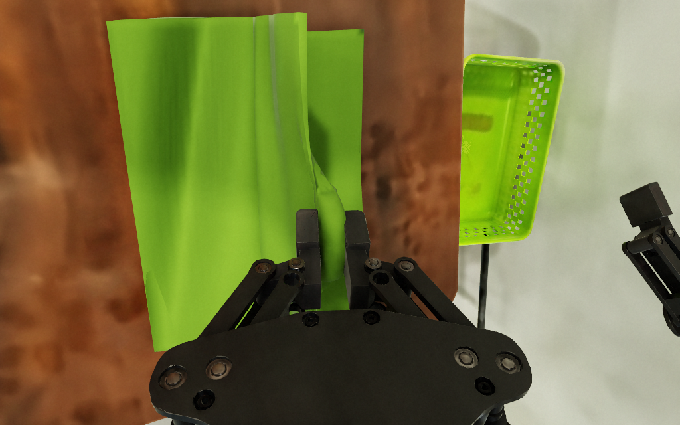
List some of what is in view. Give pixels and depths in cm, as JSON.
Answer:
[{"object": "green plastic basket", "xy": [490, 143], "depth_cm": 70.6}]

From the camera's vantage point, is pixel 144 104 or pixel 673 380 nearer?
pixel 144 104

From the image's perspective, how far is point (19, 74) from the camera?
7.62 inches

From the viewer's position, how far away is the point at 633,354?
26.83 inches

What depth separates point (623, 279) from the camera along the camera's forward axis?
670 mm

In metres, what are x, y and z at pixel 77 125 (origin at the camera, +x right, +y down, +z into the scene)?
(-0.122, -0.040, 0.207)

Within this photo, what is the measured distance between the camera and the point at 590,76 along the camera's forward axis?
0.650 m

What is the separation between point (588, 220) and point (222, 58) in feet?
2.219

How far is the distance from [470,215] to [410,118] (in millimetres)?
503

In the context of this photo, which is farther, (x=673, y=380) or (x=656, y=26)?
(x=673, y=380)

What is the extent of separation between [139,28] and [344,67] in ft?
0.336

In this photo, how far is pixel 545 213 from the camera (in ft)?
2.582

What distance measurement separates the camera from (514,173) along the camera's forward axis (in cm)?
70.6

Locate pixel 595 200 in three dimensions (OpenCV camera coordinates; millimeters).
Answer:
(392, -19, 687)

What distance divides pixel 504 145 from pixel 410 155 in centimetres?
49.3

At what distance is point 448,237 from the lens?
1.017 feet

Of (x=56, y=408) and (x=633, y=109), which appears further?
(x=633, y=109)

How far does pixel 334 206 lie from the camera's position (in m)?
0.156
